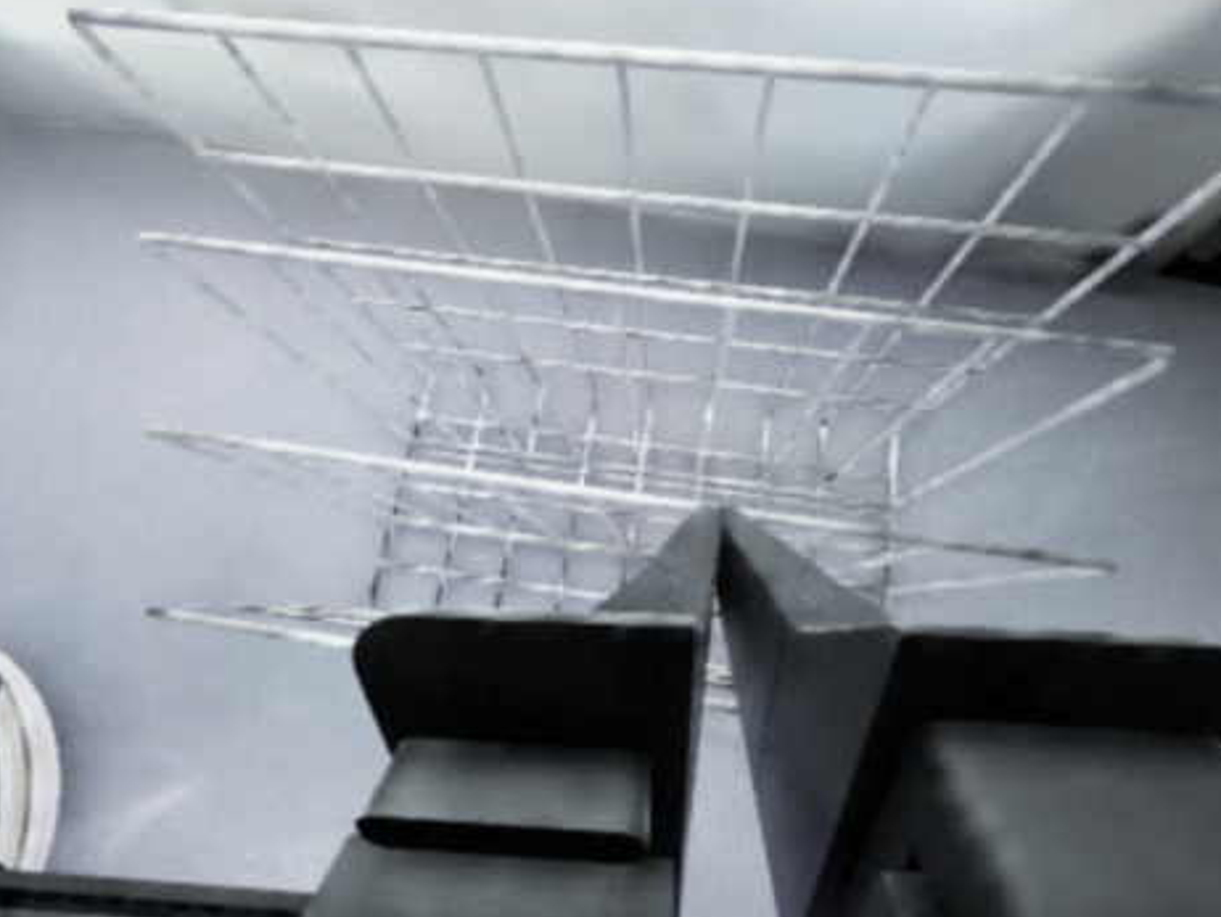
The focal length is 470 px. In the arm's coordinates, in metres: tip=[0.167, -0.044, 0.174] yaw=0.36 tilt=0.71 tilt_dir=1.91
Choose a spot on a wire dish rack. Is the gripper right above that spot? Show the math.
Wire dish rack: pixel (648, 59)
Spot straight below the gripper: (689, 569)
Gap right in the picture ≈ -0.017 m
Gap up in the picture ≈ 0.081 m
Picture right, in the arm's axes = (cos(yaw), sin(yaw)) = (cos(0.36), sin(0.36)) = (0.936, 0.352)
Picture up, in the arm's axes = (-sin(yaw), cos(yaw)) = (-0.352, 0.936)
Move = gap right × picture right + gap up × picture up = -0.017 × (0.936, 0.352) + 0.081 × (-0.352, 0.936) = (-0.044, 0.070) m
New position = tip + move = (0.167, -0.044) + (-0.044, 0.070) = (0.123, 0.026) m
Distance to move = √((-0.044)² + 0.070²) = 0.083 m
Lined up (within 0.02 m)? 0.083 ≥ 0.02, so no
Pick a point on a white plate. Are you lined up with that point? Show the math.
White plate: pixel (33, 743)
Spot straight below the gripper: (689, 569)
Gap right in the picture ≈ -0.259 m
Gap up in the picture ≈ -0.080 m
Picture right, in the arm's axes = (cos(yaw), sin(yaw)) = (cos(0.36), sin(0.36)) = (0.936, 0.352)
Picture up, in the arm's axes = (-sin(yaw), cos(yaw)) = (-0.352, 0.936)
Move = gap right × picture right + gap up × picture up = -0.259 × (0.936, 0.352) + (-0.080) × (-0.352, 0.936) = (-0.214, -0.166) m
New position = tip + move = (0.167, -0.044) + (-0.214, -0.166) = (-0.047, -0.210) m
Distance to move = √((-0.214)² + (-0.166)²) = 0.271 m
Lined up (within 0.02 m)? 0.271 ≥ 0.02, so no
